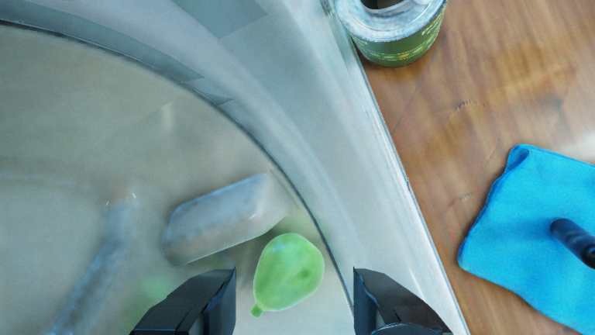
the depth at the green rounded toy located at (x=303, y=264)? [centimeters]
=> The green rounded toy located at (x=303, y=264) lies at roughly 15.1 centimeters from the camera.
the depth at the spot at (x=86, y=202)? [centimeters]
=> The spot at (x=86, y=202) lies at roughly 15.4 centimeters from the camera.
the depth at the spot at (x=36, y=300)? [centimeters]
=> The spot at (x=36, y=300) lies at roughly 12.4 centimeters from the camera.
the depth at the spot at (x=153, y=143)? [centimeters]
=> The spot at (x=153, y=143) lies at roughly 13.9 centimeters from the camera.
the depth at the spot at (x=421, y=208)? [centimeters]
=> The spot at (x=421, y=208) lies at roughly 25.7 centimeters from the camera.
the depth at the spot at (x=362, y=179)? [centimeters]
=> The spot at (x=362, y=179) lies at roughly 17.6 centimeters from the camera.
